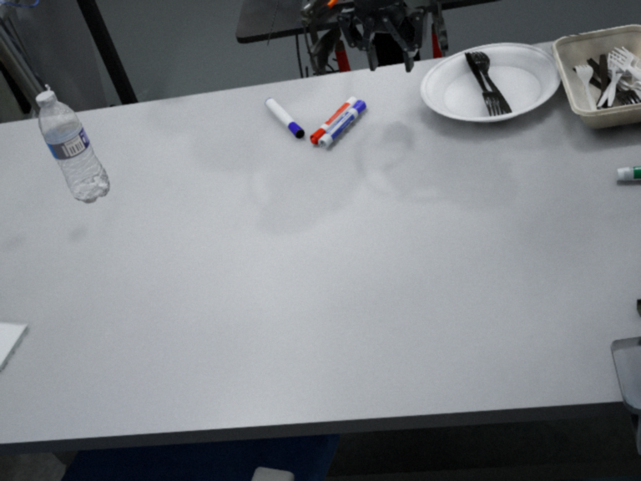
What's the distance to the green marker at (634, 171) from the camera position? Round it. approximately 116 cm
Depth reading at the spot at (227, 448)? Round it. approximately 134 cm
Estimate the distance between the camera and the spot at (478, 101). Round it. approximately 139 cm
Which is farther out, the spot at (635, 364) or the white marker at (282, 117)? the white marker at (282, 117)
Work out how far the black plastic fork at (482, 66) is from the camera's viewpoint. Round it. approximately 141 cm
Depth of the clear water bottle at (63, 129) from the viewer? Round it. approximately 131 cm
